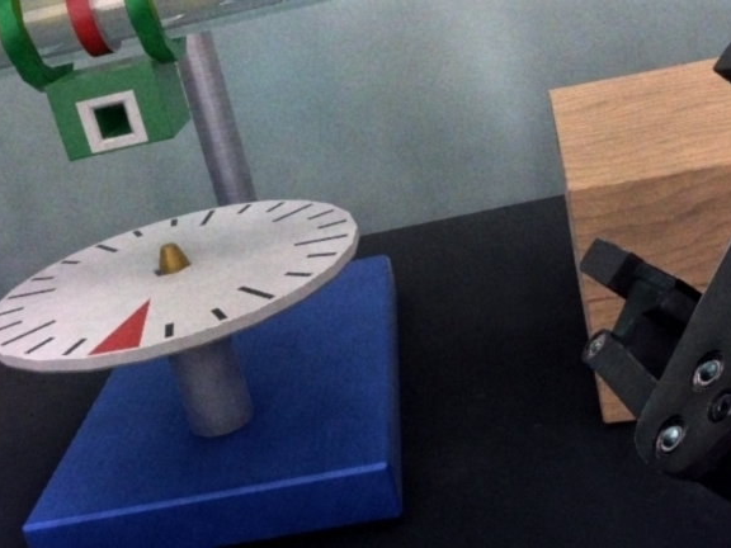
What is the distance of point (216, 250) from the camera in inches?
11.36

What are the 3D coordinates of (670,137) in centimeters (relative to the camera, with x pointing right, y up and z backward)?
(9.0, 4.0, -28.5)

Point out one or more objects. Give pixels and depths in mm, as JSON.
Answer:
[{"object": "dial", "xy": [220, 300], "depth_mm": 248}]

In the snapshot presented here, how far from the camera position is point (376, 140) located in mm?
502

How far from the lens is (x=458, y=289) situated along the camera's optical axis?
41.0 centimetres

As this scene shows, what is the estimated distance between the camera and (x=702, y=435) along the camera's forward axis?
0.400 ft

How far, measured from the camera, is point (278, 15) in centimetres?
47.8

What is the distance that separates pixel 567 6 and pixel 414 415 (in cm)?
25.2

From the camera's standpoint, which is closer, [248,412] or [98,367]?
[98,367]

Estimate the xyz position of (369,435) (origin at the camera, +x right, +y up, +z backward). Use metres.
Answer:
(0.001, -0.046, -0.273)

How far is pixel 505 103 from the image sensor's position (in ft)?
1.620

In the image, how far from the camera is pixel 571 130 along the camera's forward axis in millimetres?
317

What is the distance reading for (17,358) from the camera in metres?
0.243

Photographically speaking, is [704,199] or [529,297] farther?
[529,297]

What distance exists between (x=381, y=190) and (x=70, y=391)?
0.198 metres

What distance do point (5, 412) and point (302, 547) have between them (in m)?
0.186

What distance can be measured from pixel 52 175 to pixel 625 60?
306 mm

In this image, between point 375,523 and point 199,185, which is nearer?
point 375,523
